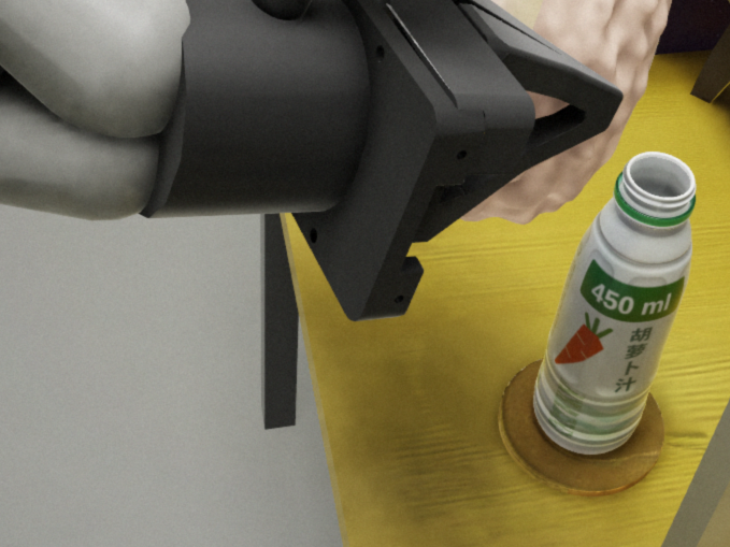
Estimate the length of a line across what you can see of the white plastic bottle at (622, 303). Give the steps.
Physical span ≈ 6.0 cm
Edge pixels: (564, 283), (673, 321)
Span in pixels = √((673 - 564)² + (321 - 283)²) = 115 px
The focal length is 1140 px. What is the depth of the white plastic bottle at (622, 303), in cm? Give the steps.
Depth = focal length · physical span / span in pixels = 1140 · 6.0 / 115 = 59.5 cm
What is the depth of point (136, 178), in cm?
25.8
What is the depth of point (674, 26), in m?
0.95
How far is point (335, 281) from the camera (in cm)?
28.7
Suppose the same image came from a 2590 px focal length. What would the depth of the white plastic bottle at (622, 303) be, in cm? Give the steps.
Depth = focal length · physical span / span in pixels = 2590 · 6.0 / 115 = 135.1 cm
